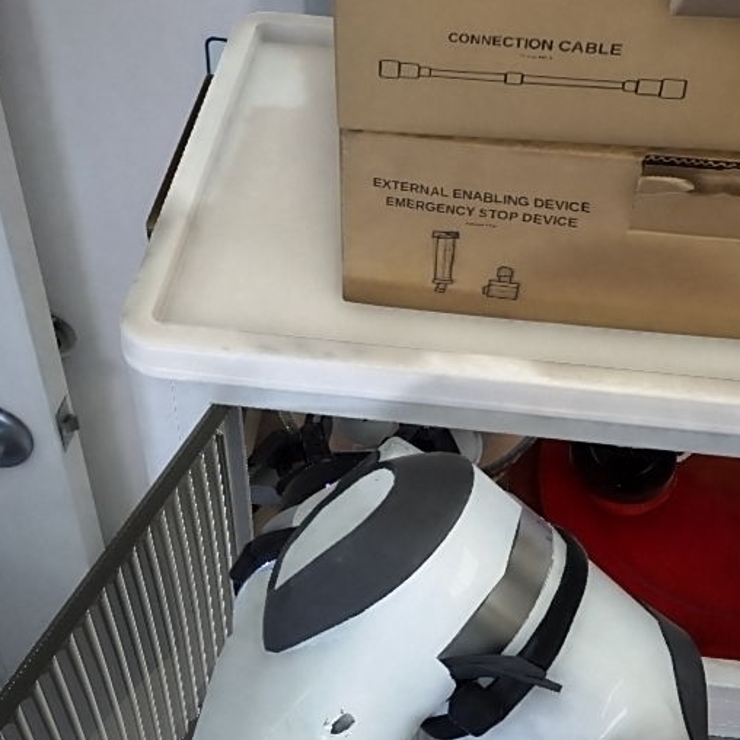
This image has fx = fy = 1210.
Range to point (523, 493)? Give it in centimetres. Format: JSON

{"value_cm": 82.6}

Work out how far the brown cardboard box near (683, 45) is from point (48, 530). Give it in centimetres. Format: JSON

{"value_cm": 105.8}

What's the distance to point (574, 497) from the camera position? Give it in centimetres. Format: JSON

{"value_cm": 81.8}

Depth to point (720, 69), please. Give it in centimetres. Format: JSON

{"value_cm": 46.1}

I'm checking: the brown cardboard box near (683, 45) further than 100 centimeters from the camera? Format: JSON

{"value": false}

